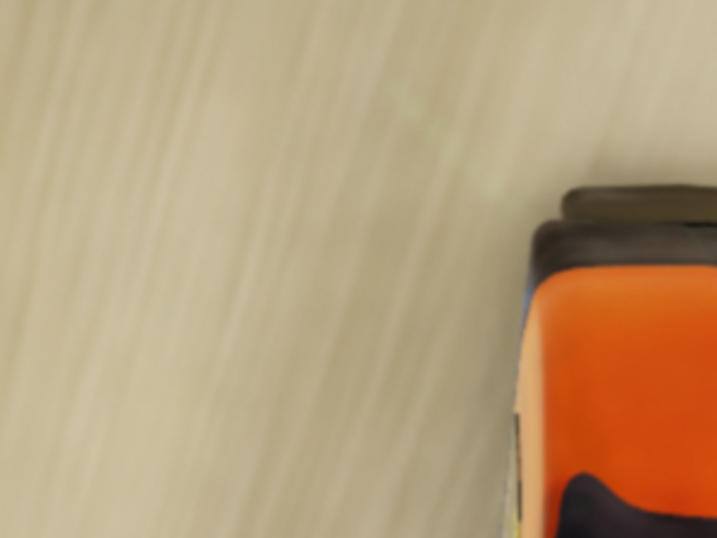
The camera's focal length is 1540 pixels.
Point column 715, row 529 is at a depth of 0.143 m.
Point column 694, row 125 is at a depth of 0.202 m.
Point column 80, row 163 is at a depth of 0.208 m.
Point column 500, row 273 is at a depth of 0.211 m.
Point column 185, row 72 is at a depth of 0.202 m.
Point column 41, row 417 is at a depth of 0.222 m.
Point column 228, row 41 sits 0.201 m from the camera.
